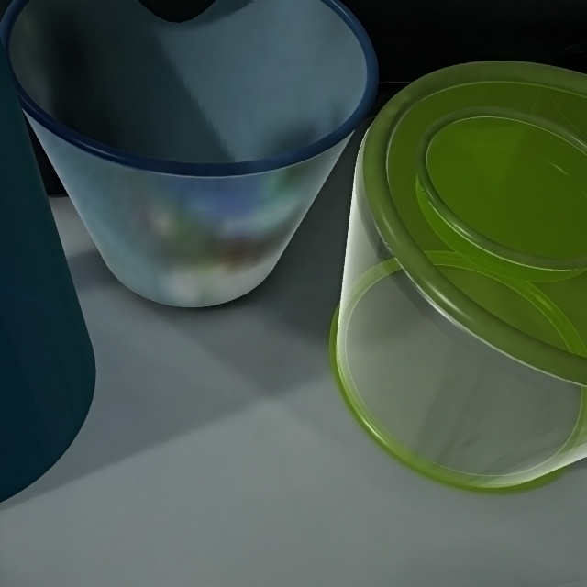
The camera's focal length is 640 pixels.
Checking: how far is point (381, 448) from my camera right now? No need to be exact. Answer: 0.18 m
quick check: point (114, 62) or point (148, 567) closer to cam? Answer: point (148, 567)
Please give distance of point (27, 552) from point (359, 83). No need to be exact. Answer: 0.14 m
Point (207, 284) is how far from the camera? No need to be exact. Answer: 0.17 m
What's the distance from my viewpoint to point (101, 401)? No need to be exact. Answer: 0.17 m
Point (27, 552) closer than 0.4 m to the lens? Answer: yes
Say the depth of point (359, 83). No need to be exact. Answer: 0.16 m
